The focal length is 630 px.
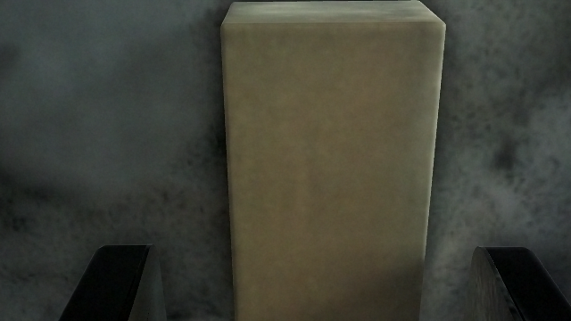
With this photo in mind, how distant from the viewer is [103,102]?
8.7cm

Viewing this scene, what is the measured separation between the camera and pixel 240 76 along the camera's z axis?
0.229ft

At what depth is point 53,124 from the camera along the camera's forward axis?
8.8cm

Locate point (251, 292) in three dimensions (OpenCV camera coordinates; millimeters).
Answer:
(-4, 17, 81)

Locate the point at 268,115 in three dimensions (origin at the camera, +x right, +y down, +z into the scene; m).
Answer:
(-0.002, -0.005, 0.072)

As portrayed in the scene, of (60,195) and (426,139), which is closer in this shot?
(426,139)

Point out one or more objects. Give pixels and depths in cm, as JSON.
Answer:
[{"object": "wooden block", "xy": [367, 156], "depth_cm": 7.4}]

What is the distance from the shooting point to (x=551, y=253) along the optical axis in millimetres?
96

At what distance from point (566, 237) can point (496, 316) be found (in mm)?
33

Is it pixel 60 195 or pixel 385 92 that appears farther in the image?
pixel 60 195

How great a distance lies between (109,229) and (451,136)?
0.052 metres

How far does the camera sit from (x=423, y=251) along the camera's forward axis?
0.079 meters

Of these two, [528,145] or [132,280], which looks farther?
[528,145]

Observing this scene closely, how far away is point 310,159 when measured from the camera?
0.074m

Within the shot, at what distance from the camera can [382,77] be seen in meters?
0.070

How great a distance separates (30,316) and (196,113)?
45 mm

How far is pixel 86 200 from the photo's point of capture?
0.093m

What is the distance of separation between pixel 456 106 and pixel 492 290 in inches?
1.07
